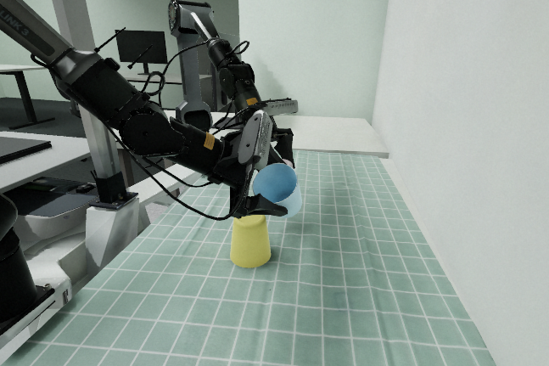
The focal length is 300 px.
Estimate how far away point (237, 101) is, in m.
0.63
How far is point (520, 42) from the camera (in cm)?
38.8
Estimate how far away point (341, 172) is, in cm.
95.6
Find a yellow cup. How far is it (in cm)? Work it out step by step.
Pixel: (254, 248)
Edges: (231, 241), (268, 241)
Apparent size = 268 - 231 = 37 px
Actual size ≈ 6.5 cm
Distance from the camera = focal length · actual size / apparent size = 300 · 6.5 / 37 = 52.7 cm
